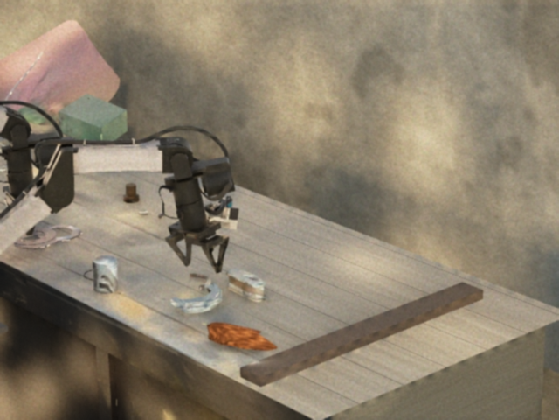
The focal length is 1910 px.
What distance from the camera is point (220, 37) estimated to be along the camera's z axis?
5.734 metres

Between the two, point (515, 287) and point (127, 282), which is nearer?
point (127, 282)

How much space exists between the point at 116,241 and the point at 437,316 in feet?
2.729

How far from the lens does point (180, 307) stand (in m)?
4.004

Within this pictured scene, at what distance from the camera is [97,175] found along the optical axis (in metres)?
4.824

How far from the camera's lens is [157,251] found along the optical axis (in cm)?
433.7

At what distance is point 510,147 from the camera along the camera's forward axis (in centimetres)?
494.3

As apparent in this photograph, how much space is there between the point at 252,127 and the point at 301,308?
1.757 meters

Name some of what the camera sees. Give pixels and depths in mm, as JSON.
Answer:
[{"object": "dark stub", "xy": [127, 199], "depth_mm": 4628}, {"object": "clutch plate", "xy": [75, 234], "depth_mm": 4433}, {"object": "toothed clutch disc", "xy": [45, 230], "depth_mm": 4440}, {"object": "angular curved grey plate", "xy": [199, 308], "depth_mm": 4001}, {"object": "grey piston", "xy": [102, 283], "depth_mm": 4100}, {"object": "elongated rounded block", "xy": [241, 278], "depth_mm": 4094}]

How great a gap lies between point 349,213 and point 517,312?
152.6 centimetres

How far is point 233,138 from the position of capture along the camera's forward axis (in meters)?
5.806

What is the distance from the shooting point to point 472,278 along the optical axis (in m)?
4.177

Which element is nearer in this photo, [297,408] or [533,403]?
[297,408]

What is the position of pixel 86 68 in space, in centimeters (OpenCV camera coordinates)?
(-56.1, -41.1, 556.1)

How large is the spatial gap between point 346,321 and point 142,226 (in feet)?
2.368

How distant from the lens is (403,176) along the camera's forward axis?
527.7 cm

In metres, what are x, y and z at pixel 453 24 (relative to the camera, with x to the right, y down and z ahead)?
(0.455, -0.485, 4.989)

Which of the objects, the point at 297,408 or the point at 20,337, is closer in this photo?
the point at 297,408
